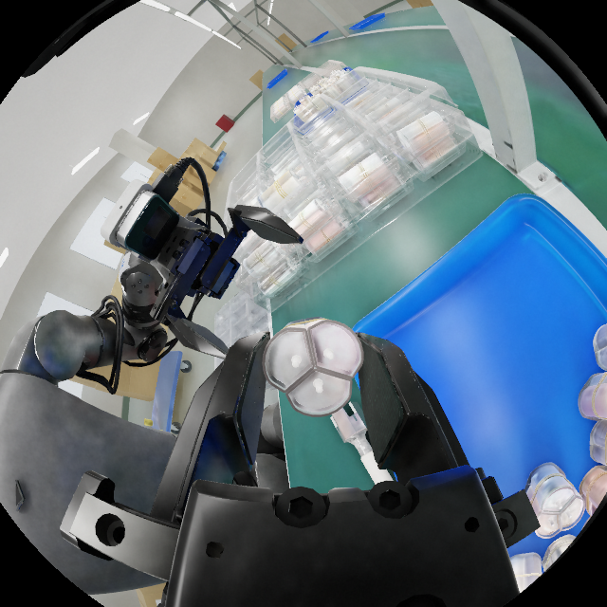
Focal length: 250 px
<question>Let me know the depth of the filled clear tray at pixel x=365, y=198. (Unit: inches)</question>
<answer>10.9 inches</answer>
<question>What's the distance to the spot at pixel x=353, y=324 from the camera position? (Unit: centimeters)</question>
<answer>28.4 centimeters</answer>
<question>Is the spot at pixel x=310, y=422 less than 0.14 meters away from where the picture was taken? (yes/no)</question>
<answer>no</answer>
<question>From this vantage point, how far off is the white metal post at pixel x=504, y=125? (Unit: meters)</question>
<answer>0.145 meters</answer>
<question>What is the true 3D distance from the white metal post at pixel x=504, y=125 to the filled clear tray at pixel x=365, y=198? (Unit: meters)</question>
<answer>0.188 meters</answer>
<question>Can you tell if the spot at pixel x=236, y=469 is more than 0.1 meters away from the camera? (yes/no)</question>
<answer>no</answer>
